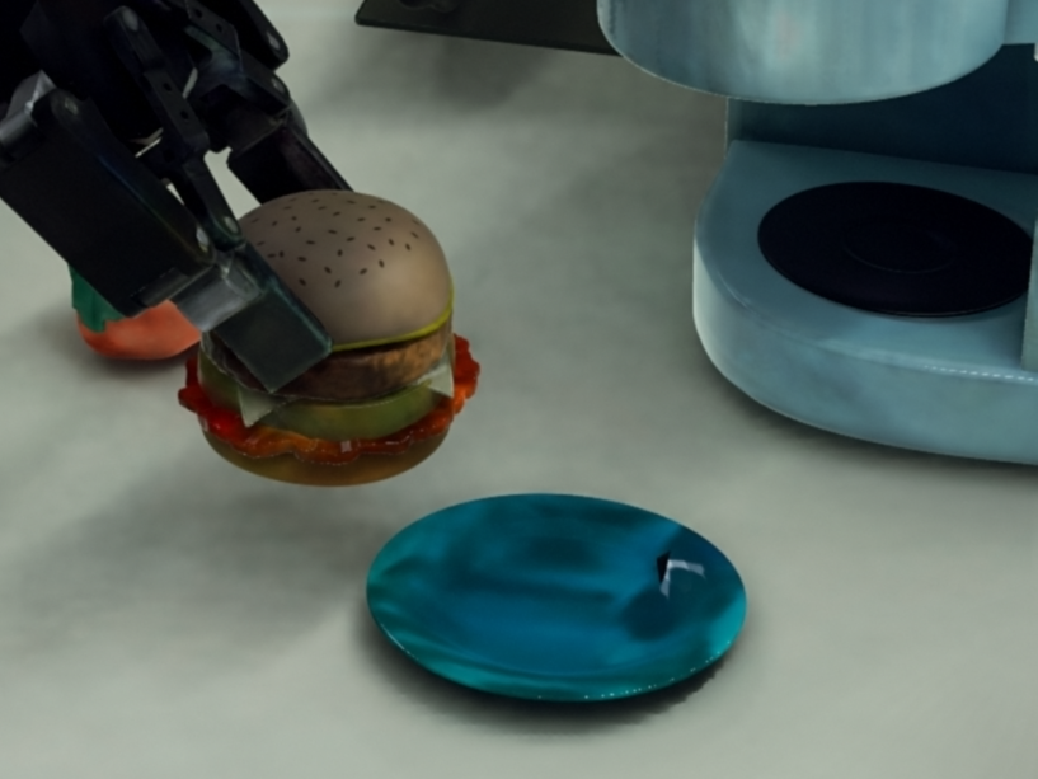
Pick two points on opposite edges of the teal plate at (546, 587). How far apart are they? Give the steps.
True size ~ 10.4 cm
Edge pixels: (366, 597), (745, 597)
Size in the image = 745 - 366 = 379 px
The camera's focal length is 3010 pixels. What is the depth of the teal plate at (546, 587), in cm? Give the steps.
Depth = focal length * true size / size in the image = 3010 * 10.4 / 379 = 82.6 cm
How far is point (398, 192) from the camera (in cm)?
105.2
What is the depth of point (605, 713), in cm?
79.4
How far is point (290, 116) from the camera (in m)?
0.82
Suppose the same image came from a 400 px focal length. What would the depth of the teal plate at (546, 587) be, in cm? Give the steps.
Depth = focal length * true size / size in the image = 400 * 10.4 / 379 = 11.0 cm
